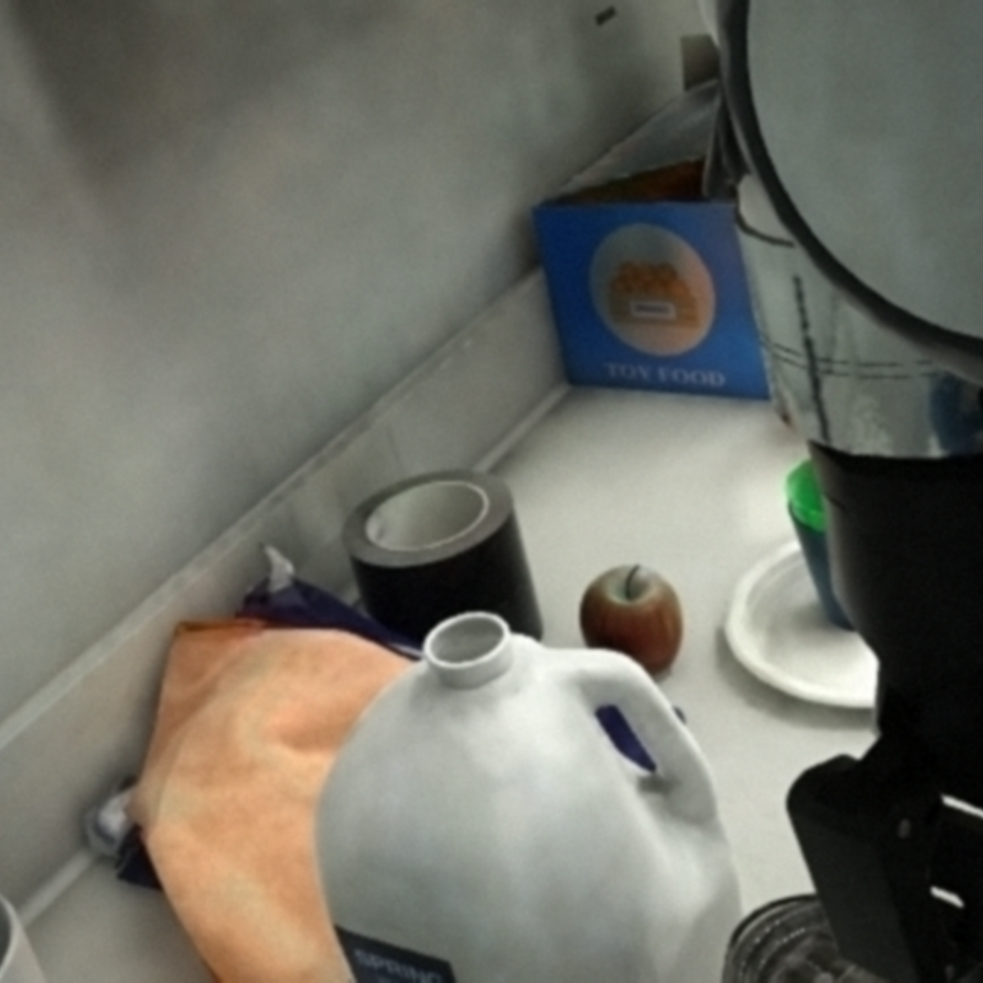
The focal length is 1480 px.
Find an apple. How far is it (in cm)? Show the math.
Pixel: (645, 603)
Endpoints: (584, 591), (683, 638)
Size in pixels = sqrt((683 - 584)**2 + (638 - 591)**2) = 110 px
Physical size ~ 6.6 cm
Depth = focal length * physical size / size in pixels = 1480 * 6.6 / 110 = 88.8 cm
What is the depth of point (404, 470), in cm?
111.1
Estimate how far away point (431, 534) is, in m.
0.997
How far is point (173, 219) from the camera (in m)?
0.910
